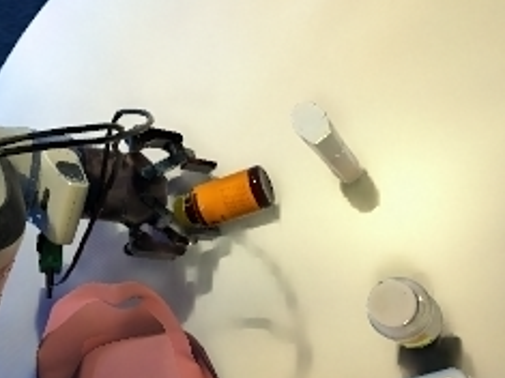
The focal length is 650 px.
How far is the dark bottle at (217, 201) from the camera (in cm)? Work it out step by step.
Actual span ≈ 9.6 cm
Edges: (187, 212), (270, 184)
Apparent span = √((270 − 187)² + (212 − 184)²) = 88 px
Depth = focal length × actual span ÷ apparent span = 650 × 9.6 ÷ 88 = 70.9 cm
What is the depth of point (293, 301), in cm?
67.3
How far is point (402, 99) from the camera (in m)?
0.679
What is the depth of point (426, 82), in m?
0.672
